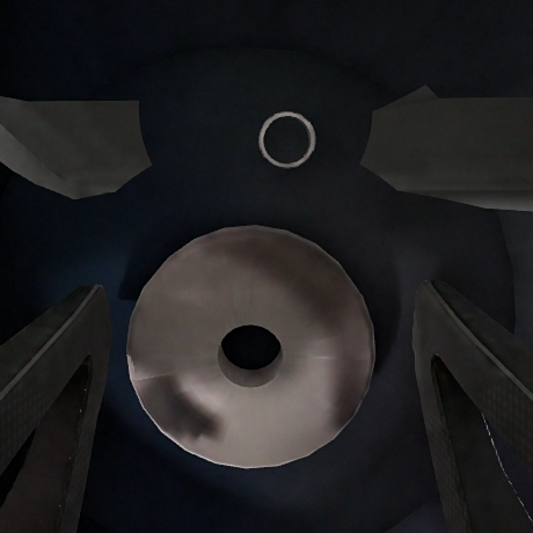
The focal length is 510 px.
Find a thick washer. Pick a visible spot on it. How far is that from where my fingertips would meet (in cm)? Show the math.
Where the fingertips would meet: at (261, 302), depth: about 10.9 cm
Thick washer: at (307, 333), depth: about 10.8 cm
Ahead = object depth - fingertip depth = 10.8 - 10.9 = -0.1 cm
Right of the fingertips: about 1.0 cm
Down from the fingertips: about 0.6 cm
Total distance = sqrt(ahead^2 + right^2 + down^2) = sqrt((-0.1)^2 + 1.0^2 + 0.6^2) = 1.2 cm
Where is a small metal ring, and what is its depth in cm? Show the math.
Location: (311, 132)
Opposite edges: (286, 111), (286, 169)
Apparent size = 169 - 111 = 58 px
Physical size: about 1.2 cm
Distance from the camera = focal length * physical size / apparent size = 510 * 1.2 / 58 = 10.6 cm
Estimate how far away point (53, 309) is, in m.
0.093
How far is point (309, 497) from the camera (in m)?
0.123
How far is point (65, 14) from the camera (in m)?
0.095
